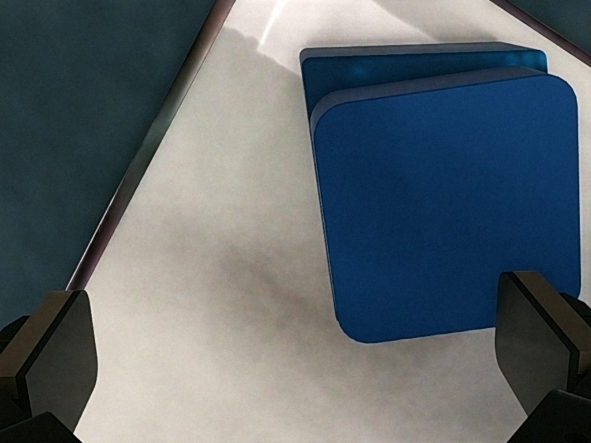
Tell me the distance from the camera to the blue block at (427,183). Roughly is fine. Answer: Roughly 17cm.
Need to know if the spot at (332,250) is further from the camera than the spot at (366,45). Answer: no
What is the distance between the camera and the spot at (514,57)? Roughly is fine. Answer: It's roughly 18cm from the lens.
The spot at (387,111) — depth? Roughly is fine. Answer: Depth: 16cm.
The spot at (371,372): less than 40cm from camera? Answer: yes
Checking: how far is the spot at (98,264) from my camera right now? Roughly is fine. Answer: The camera is 24cm from the spot at (98,264).
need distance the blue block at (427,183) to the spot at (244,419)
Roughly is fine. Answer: The distance is about 13cm.
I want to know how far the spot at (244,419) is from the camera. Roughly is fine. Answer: 26cm.
